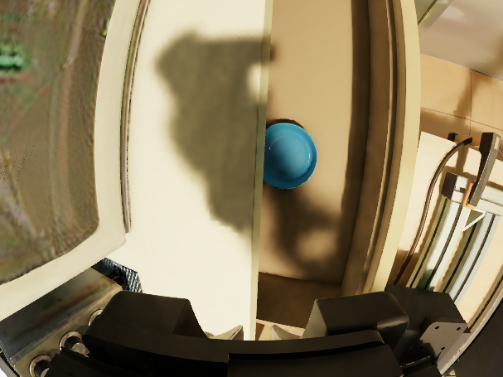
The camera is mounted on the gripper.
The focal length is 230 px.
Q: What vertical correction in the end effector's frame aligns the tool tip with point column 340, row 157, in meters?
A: up: 0.072 meters
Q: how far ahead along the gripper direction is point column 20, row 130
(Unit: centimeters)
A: 1.7 centimeters
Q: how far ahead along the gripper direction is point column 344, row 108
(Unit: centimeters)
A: 30.5 centimeters
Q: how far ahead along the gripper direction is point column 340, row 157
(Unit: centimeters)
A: 30.2 centimeters
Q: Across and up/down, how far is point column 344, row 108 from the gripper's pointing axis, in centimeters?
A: right: 15.7 centimeters / up: 16.3 centimeters
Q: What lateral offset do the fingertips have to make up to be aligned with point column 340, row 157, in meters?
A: right: 0.151 meters
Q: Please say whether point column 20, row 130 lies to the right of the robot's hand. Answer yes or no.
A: no
